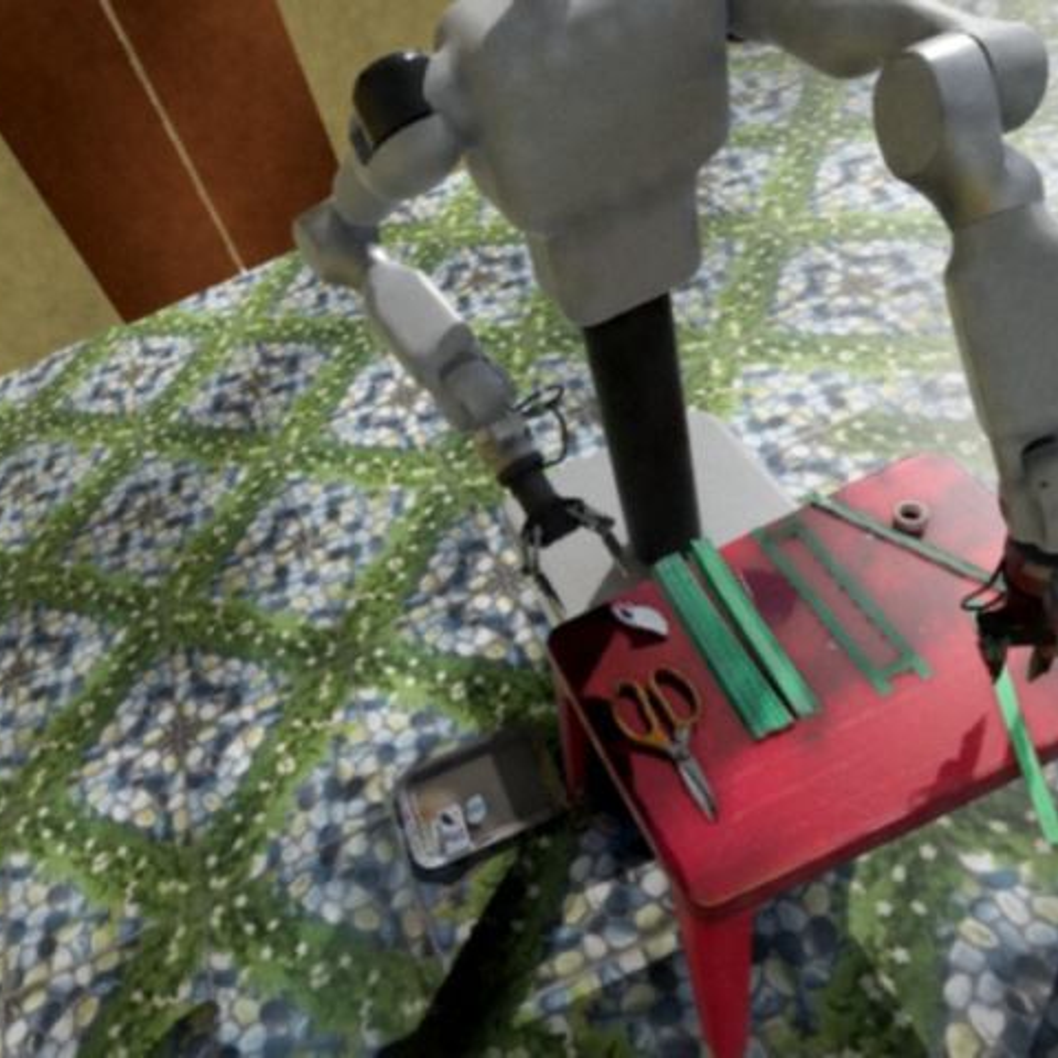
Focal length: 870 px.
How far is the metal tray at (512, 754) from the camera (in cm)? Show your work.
True span ~ 29.6 cm
Edges: (405, 825), (553, 762)
Apparent span = sqrt((553 - 405)**2 + (825 - 762)**2) = 161 px
Depth = focal length * true span / apparent span = 870 * 29.6 / 161 = 160.0 cm
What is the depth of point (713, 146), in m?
0.989
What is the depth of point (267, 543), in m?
2.264
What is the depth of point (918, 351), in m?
2.084
